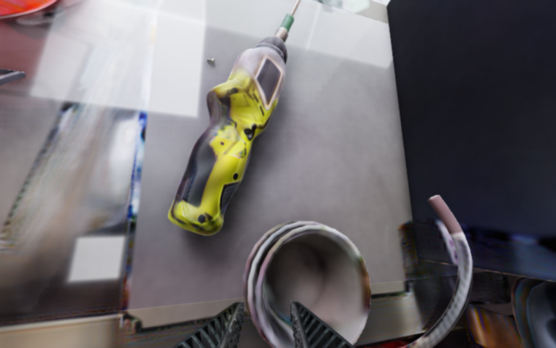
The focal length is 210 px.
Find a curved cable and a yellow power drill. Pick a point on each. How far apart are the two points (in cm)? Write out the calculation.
Curved cable: at (436, 202), depth ≈ 19.0 cm
Yellow power drill: at (243, 111), depth ≈ 18.7 cm
Difference in the image plane ≈ 19.3 cm
Depth difference = 19.0 - 18.7 = 0.3 cm
Distance = √(difference in the image plane² + depth difference²) = √(19.3² + 0.3²) = 19.3 cm
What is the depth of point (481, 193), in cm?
20.1
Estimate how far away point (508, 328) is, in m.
0.226
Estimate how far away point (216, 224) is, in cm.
16.8
